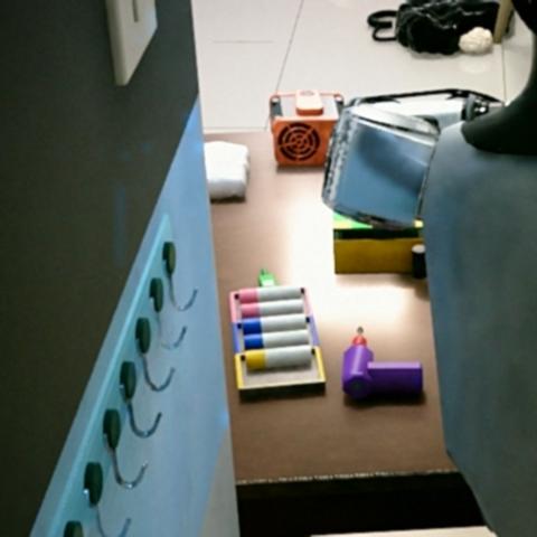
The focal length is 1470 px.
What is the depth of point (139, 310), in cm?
81.6
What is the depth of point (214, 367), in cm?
108.7
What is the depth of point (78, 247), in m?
0.693
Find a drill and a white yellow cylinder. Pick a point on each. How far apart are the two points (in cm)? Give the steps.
Drill: at (385, 380), depth ≈ 133.1 cm
White yellow cylinder: at (283, 354), depth ≈ 137.5 cm
Offset in the image plane ≈ 9.7 cm
Depth offset = 137.5 − 133.1 = 4.4 cm
Distance = √(offset in the image plane² + depth offset²) = √(9.7² + 4.4²) = 10.7 cm
